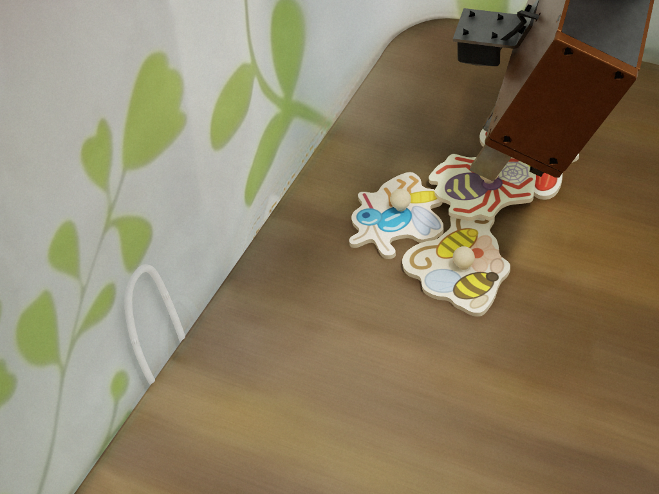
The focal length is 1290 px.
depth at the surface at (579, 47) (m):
0.602
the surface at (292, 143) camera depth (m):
0.874
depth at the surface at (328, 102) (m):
0.885
